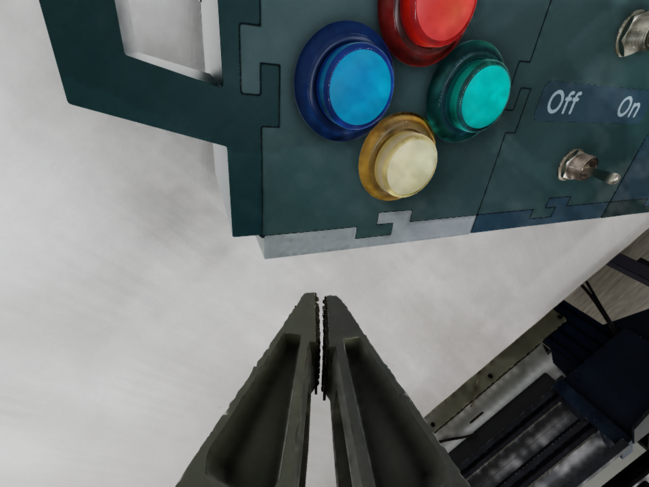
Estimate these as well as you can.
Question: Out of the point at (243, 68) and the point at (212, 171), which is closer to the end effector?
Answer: The point at (243, 68).

